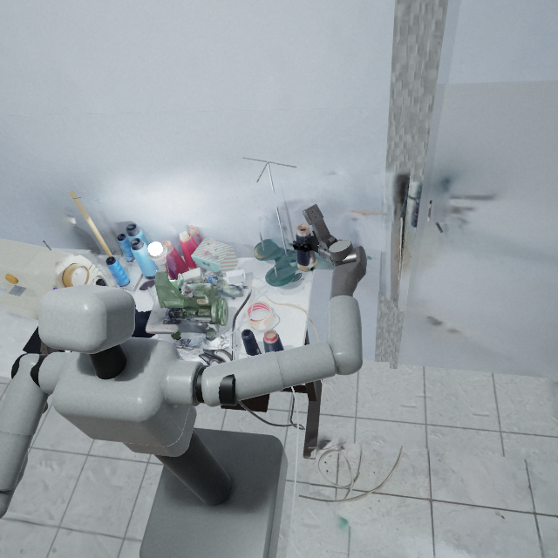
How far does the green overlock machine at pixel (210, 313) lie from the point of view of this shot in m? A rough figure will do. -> Approx. 1.5m.
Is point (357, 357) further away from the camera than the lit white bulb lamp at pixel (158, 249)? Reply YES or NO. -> NO.
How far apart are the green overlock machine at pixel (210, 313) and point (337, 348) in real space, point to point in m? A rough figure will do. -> Approx. 0.6m.
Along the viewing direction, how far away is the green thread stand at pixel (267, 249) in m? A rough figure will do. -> Approx. 1.7m.
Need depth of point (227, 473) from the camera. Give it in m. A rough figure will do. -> Approx. 1.8m.
